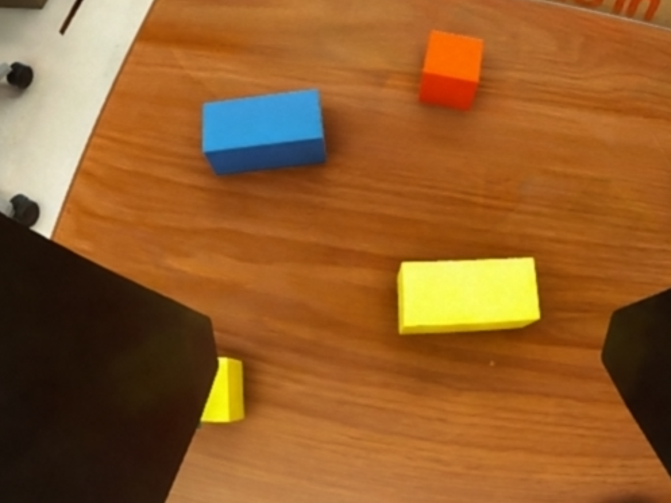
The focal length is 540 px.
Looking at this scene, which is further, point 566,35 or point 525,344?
point 566,35

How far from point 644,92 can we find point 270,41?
9.26 inches

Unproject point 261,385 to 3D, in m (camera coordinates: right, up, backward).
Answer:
(-0.035, -0.064, -0.252)

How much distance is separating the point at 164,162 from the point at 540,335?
21.7 centimetres

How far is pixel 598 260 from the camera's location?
260 millimetres

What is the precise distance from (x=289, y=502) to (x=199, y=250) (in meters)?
0.131

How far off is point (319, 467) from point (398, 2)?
0.271m

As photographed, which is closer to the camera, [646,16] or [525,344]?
[525,344]

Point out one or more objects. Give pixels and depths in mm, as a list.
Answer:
- blue rectangular block (273, 123): 259 mm
- yellow block (484, 304): 229 mm
- red cube (446, 54): 265 mm

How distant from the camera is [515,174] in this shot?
0.276 metres

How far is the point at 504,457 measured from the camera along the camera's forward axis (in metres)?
0.236

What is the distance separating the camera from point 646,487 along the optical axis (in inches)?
8.84

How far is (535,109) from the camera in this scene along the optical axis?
0.941 feet

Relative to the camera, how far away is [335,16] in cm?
31.2

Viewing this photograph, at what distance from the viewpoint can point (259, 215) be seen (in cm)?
27.6

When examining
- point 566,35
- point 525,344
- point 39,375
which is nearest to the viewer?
point 39,375

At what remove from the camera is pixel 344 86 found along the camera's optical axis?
29.6 centimetres

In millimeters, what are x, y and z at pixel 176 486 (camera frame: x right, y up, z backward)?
(-76, -114, -239)
